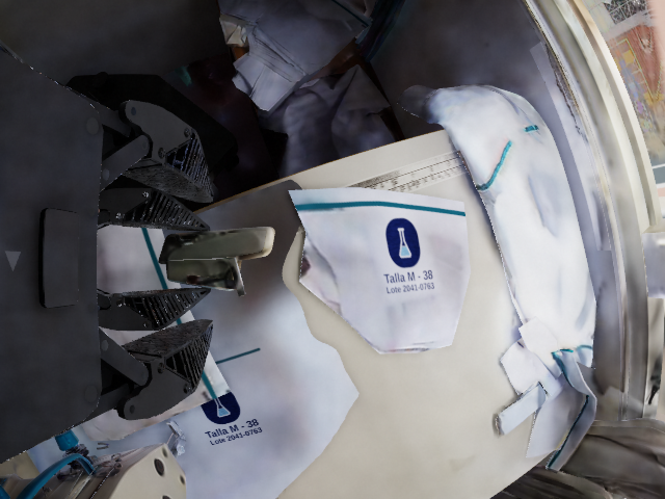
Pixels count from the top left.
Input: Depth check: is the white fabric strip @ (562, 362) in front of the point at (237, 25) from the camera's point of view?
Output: Yes
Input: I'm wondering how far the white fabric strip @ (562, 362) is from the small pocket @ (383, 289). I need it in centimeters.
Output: 29.8 centimeters
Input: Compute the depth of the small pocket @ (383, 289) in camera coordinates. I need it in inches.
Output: 13.2 inches
